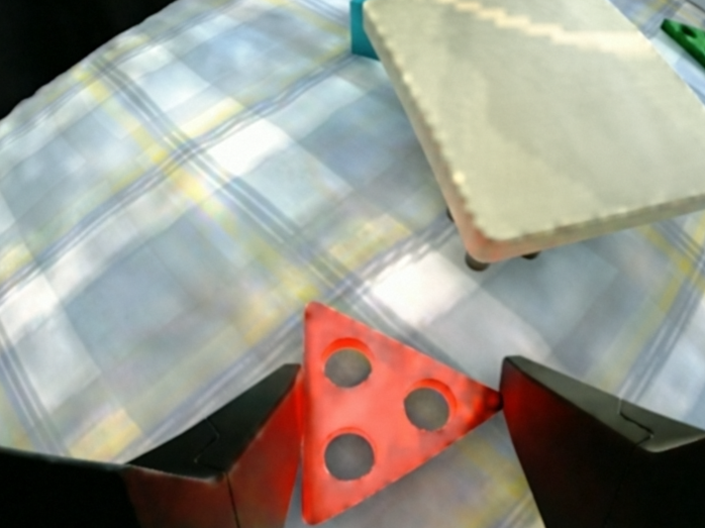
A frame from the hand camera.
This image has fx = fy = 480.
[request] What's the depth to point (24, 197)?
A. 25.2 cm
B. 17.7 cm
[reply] B.
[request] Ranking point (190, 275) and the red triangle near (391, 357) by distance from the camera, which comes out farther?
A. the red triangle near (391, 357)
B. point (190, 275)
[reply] B.
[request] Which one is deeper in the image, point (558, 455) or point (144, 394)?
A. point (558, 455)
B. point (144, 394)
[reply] B.
